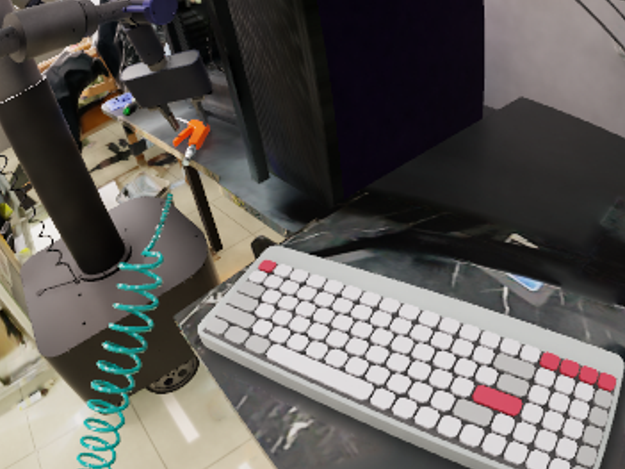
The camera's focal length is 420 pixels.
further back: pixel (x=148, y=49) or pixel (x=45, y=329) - pixel (x=45, y=329)
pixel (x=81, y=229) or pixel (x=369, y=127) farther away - pixel (x=81, y=229)
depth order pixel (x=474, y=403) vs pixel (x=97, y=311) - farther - pixel (x=97, y=311)
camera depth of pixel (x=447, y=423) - 11.0 inches
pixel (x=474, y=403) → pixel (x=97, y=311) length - 38.9 inches
